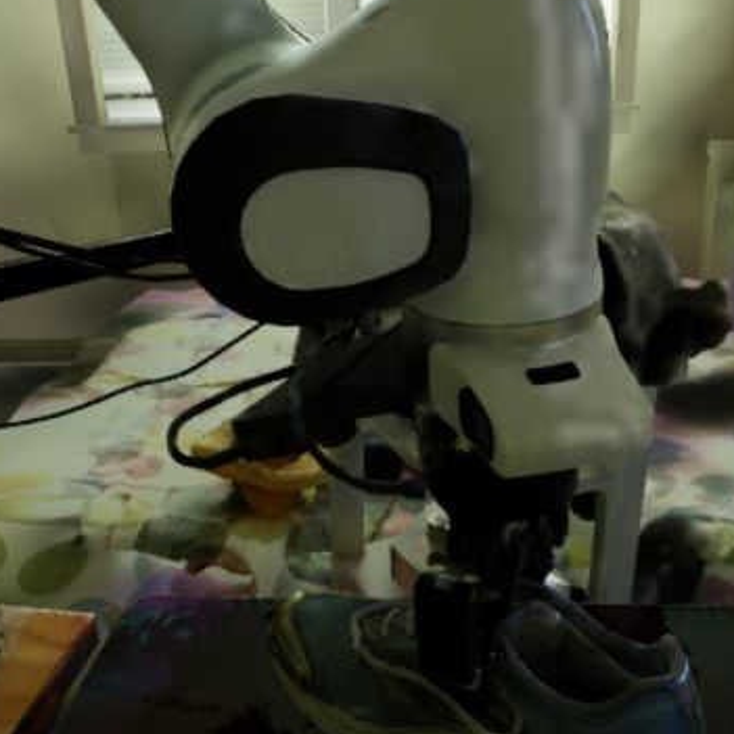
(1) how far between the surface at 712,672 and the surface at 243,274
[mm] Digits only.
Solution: 476
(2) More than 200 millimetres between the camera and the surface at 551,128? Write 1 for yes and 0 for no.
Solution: 1
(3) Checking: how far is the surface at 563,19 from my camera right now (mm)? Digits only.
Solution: 352
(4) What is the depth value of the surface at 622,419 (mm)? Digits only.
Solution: 371
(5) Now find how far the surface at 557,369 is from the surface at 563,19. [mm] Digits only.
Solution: 127
